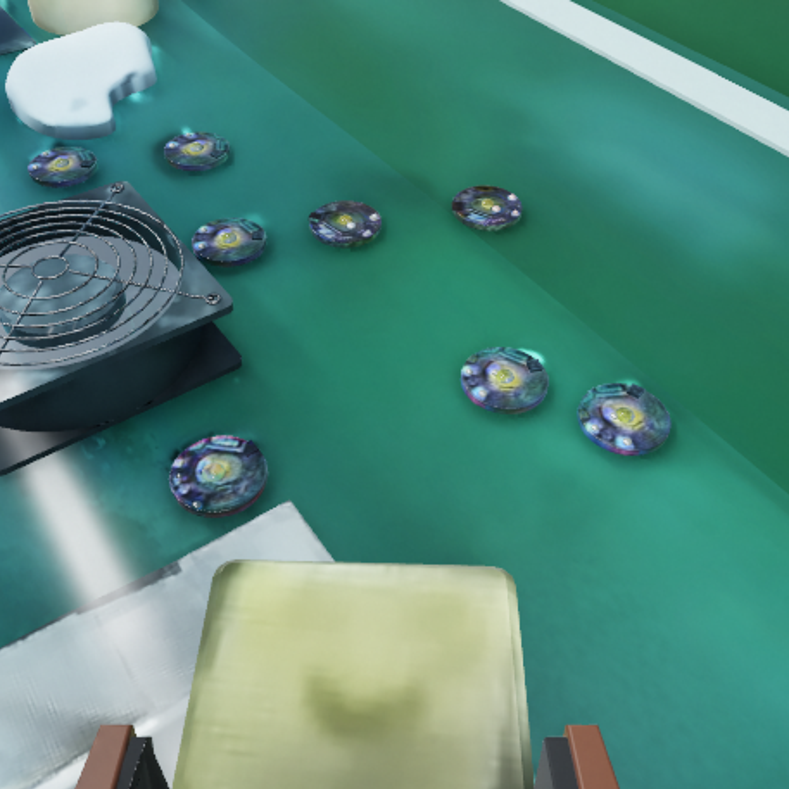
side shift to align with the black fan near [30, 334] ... Left: 14.8cm.
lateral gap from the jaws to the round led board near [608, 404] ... Right: 10.8cm.
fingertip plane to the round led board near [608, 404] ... 23.9cm.
